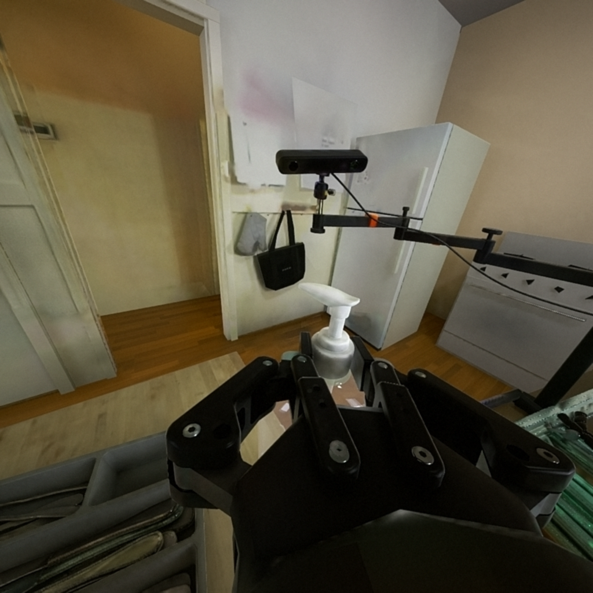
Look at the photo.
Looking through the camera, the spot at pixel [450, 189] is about 1.578 m away.
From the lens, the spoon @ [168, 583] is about 0.225 m away.
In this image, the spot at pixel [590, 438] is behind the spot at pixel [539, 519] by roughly 0.364 m.
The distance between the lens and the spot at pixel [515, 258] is 0.489 m.
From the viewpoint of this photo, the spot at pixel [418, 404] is 0.113 m away.
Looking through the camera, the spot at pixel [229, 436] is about 0.071 m away.
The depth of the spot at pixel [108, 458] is 0.295 m.
